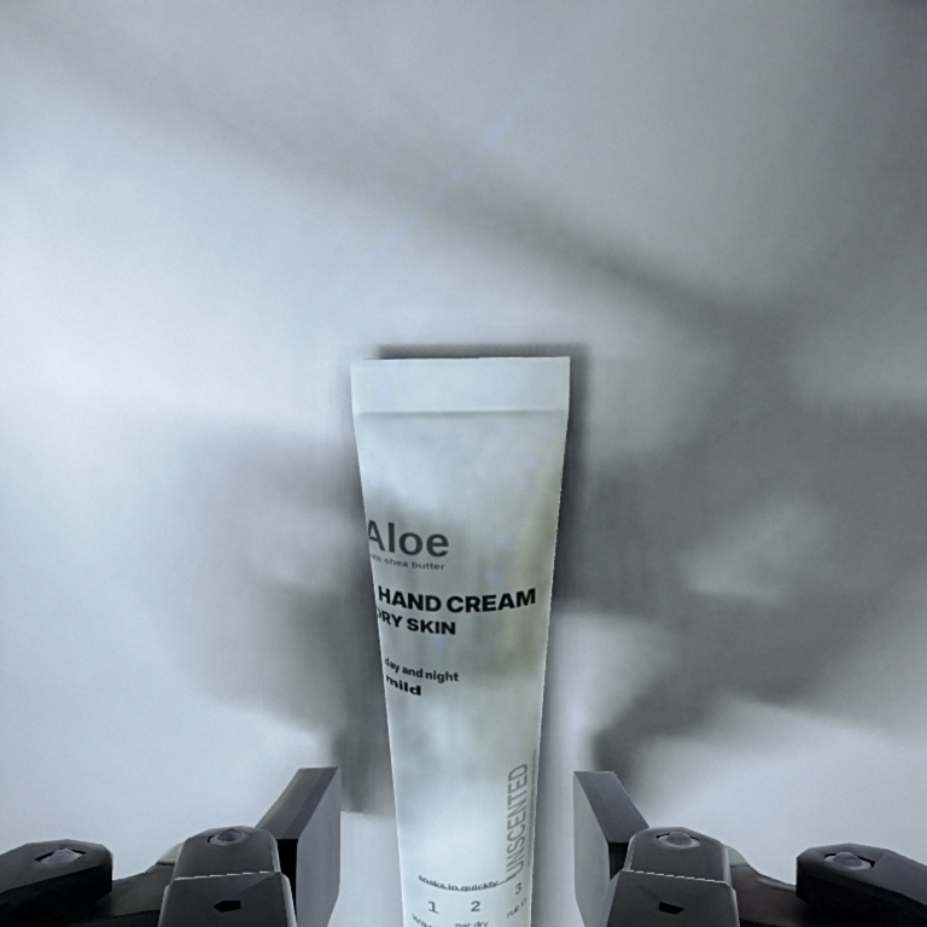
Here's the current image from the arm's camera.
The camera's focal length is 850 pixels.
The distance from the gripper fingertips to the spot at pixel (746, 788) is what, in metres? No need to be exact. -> About 0.06 m
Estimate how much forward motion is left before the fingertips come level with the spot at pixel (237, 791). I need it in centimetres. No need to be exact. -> About 1 cm
